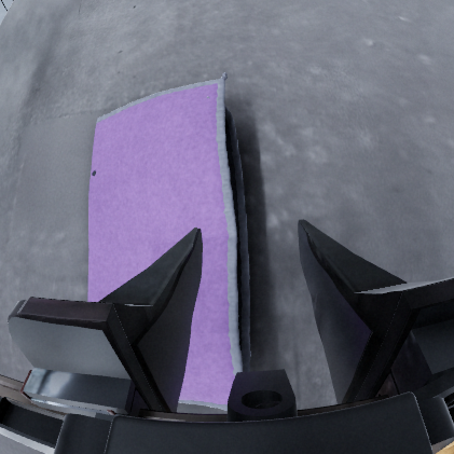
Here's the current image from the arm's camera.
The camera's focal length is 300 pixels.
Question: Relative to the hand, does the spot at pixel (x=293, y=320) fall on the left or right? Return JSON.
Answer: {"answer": "right"}

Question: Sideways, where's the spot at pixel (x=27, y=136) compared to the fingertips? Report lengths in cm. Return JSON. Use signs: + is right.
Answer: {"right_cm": -21}

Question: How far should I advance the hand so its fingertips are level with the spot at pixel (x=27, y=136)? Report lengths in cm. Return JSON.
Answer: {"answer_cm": 14}

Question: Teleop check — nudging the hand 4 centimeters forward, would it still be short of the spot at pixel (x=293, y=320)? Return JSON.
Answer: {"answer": false}

